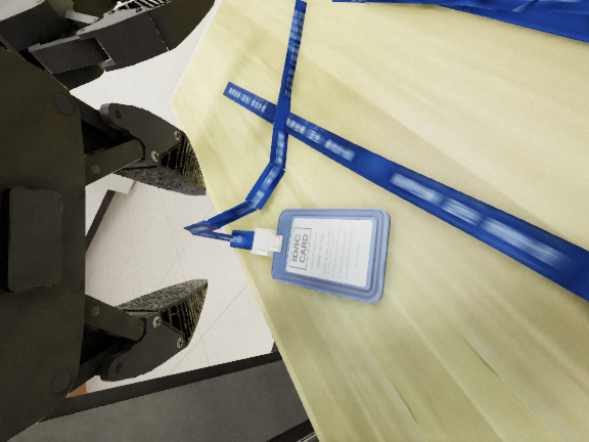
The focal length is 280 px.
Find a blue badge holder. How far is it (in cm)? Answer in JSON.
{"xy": [350, 250], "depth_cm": 21.5}
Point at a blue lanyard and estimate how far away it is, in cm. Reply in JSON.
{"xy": [478, 216], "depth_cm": 16.4}
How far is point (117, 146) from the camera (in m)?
0.105
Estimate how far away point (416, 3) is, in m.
0.215
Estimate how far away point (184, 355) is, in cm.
167.2
